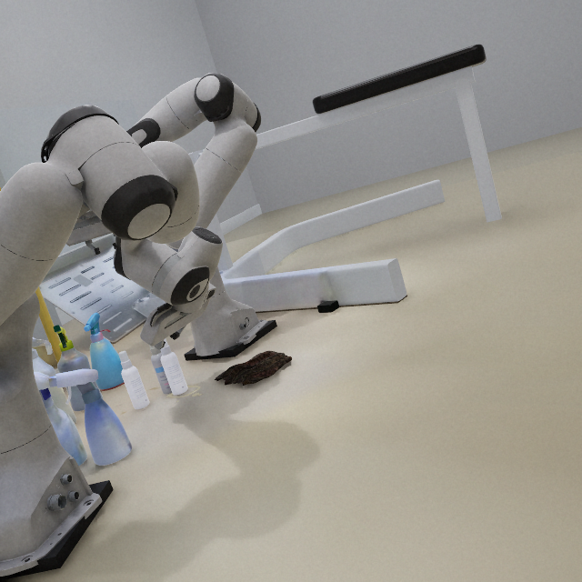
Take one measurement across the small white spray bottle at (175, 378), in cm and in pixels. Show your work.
Real size ≈ 9.6 cm
Opposite edges: (167, 354), (181, 393)
Size in pixels = √((181 - 167)² + (393 - 354)²) = 41 px
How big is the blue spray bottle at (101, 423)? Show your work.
Real size ≈ 12.0 cm
Opposite edges: (93, 402), (116, 461)
Size in pixels = √((116 - 93)² + (461 - 402)²) = 63 px
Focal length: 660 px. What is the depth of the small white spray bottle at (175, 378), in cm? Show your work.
Distance = focal length · real size / size in pixels = 660 · 9.6 / 41 = 154.5 cm
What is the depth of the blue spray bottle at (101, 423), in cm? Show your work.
Distance = focal length · real size / size in pixels = 660 · 12.0 / 63 = 125.7 cm
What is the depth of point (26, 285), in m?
0.922
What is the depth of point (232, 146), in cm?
160.7
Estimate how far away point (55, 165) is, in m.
0.892
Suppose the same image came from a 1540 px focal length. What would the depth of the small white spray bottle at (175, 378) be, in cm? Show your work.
Distance = focal length · real size / size in pixels = 1540 · 9.6 / 41 = 360.6 cm
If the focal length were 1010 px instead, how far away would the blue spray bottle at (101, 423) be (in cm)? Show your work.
Distance = focal length · real size / size in pixels = 1010 · 12.0 / 63 = 192.4 cm
